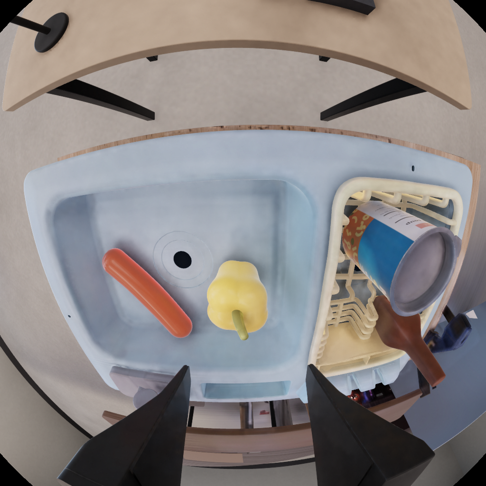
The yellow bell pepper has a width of 4.8 cm.
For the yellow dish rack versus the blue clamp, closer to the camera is the yellow dish rack.
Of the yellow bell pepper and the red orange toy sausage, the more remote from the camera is the red orange toy sausage.
